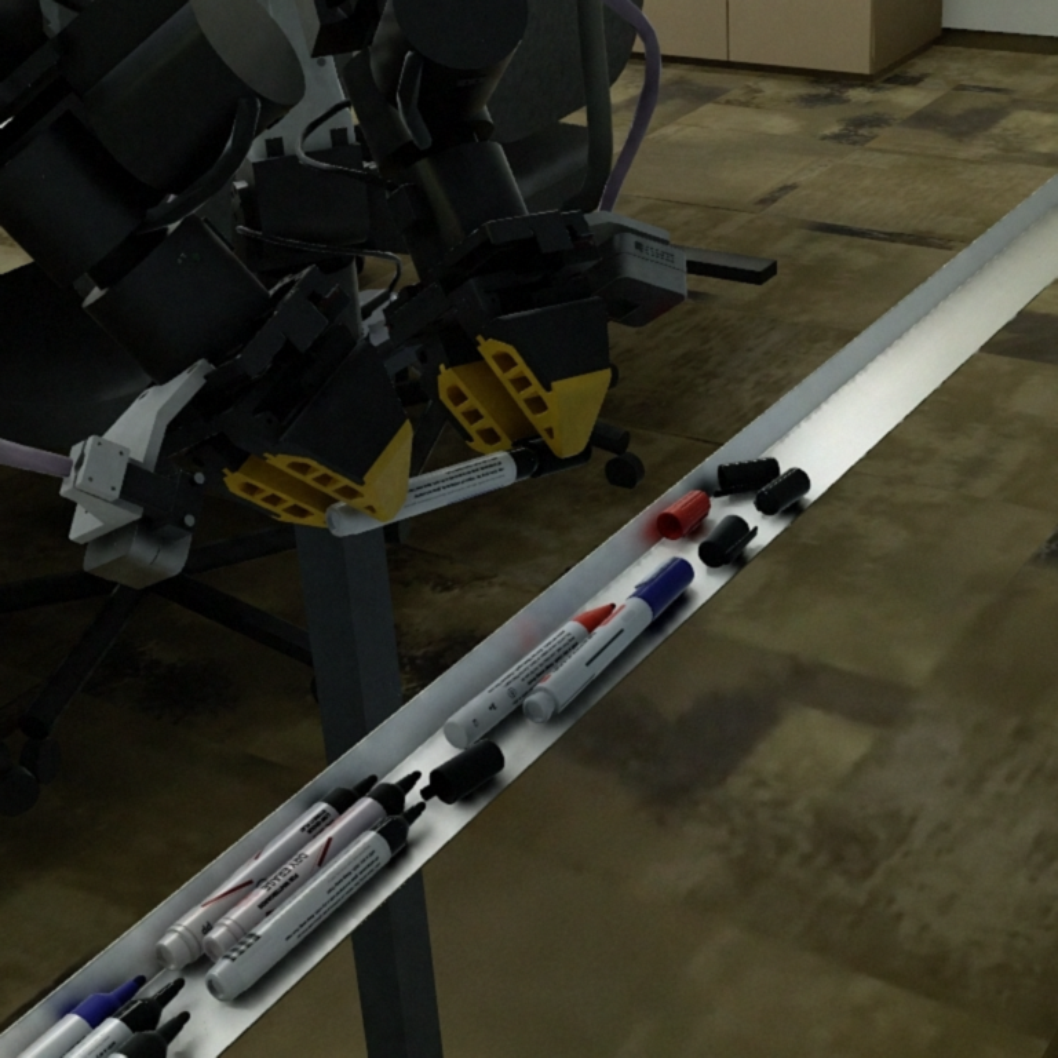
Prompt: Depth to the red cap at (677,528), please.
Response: 993 mm

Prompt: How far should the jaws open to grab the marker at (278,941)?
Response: 15 mm

